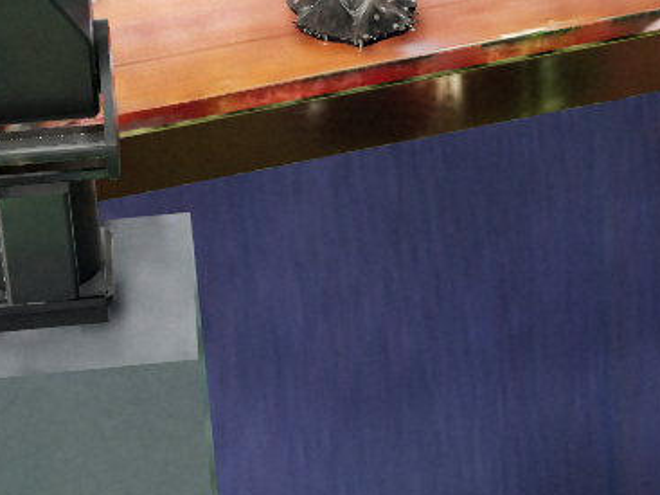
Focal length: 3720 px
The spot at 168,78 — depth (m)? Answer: 1.97
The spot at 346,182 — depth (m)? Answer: 2.47
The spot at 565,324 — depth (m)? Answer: 2.57
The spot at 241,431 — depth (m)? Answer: 2.53
